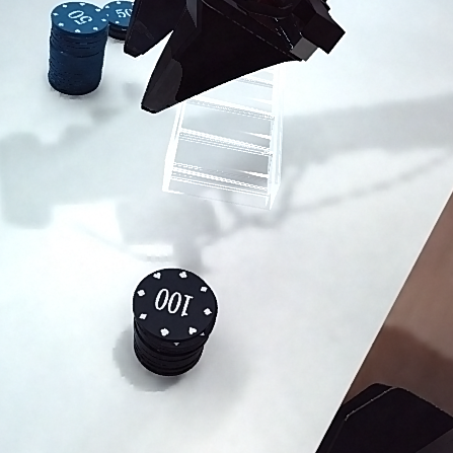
farthest of the black chip at pixel [181, 310] and the blue chip at pixel [82, 20]:
the blue chip
